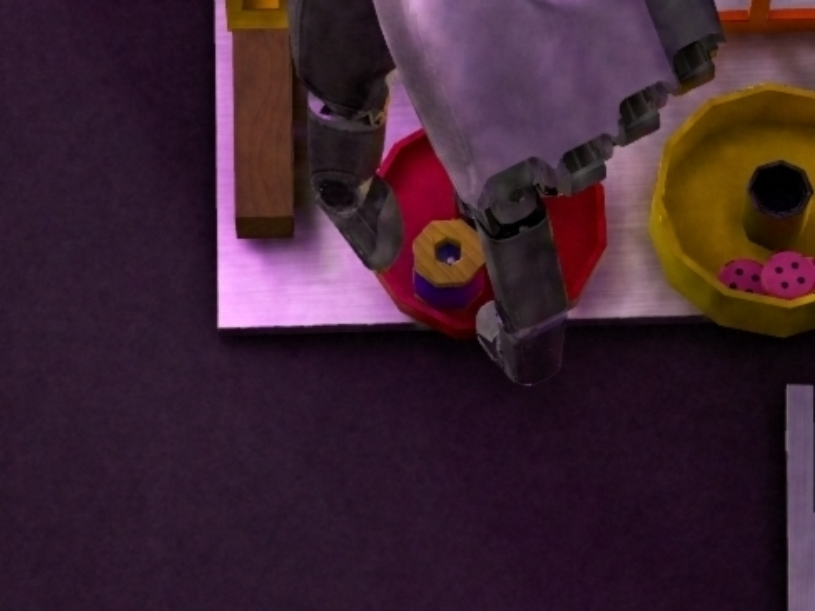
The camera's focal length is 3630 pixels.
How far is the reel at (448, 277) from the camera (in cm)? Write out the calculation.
Real span ≈ 2.9 cm
Edges: (448, 220), (448, 312)
Span in pixels = 312 - 220 = 92 px
Distance = focal length * real span / span in pixels = 3630 * 2.9 / 92 = 114.4 cm
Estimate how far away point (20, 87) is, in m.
1.156
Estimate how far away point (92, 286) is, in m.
1.128
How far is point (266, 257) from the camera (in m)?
1.123
